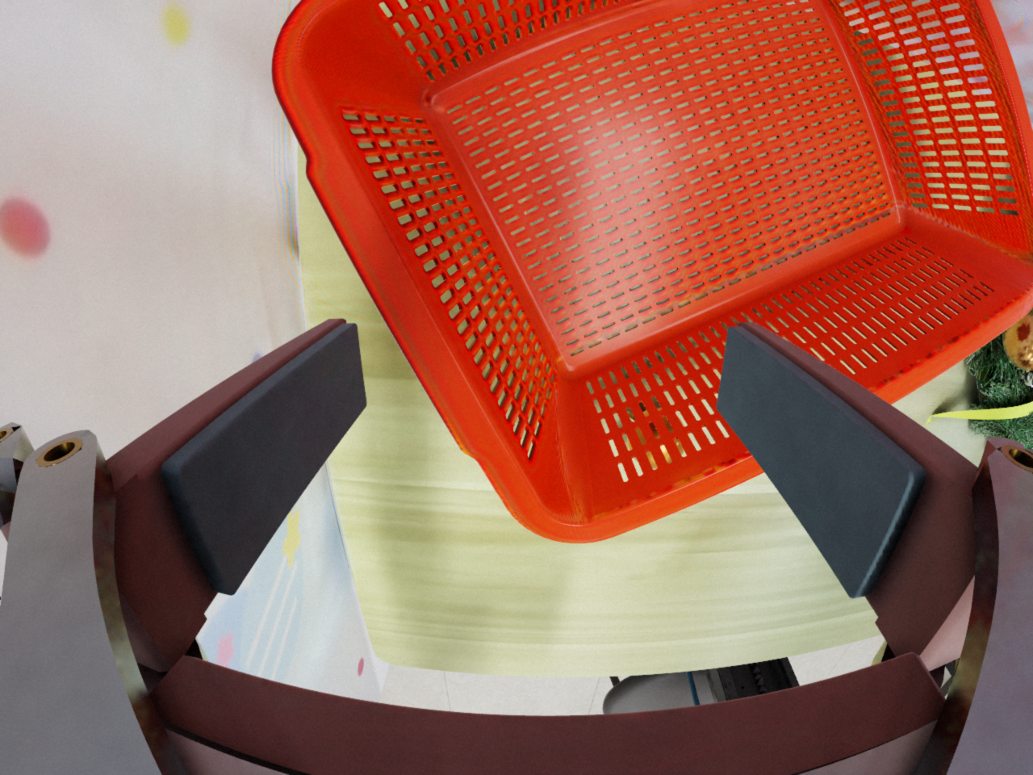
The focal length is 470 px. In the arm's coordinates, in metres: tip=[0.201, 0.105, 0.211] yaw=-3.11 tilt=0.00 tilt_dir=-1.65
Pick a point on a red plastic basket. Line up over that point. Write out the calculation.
Red plastic basket: pixel (311, 81)
Going straight down, the gripper lands at: (537, 260)
Error right in the image: about -0.086 m
Error up in the image: about 0.088 m
Image right, in the arm's axes = (cos(yaw), sin(yaw)) = (cos(-3.11), sin(-3.11)) = (-1.000, -0.032)
Image up, in the arm's axes = (-sin(yaw), cos(yaw)) = (0.032, -1.000)
Move = error right * image right + error up * image up = -0.086 * (-1.000, -0.032) + 0.088 * (0.032, -1.000) = (0.089, -0.085) m
Target = tip + move = (0.201, 0.105) + (0.089, -0.085) = (0.290, 0.020) m
Distance to move = sqrt(0.089^2 + (-0.085)^2) = 0.123 m
Already lined up (within 0.02 m)? 0.123 >= 0.02, so no
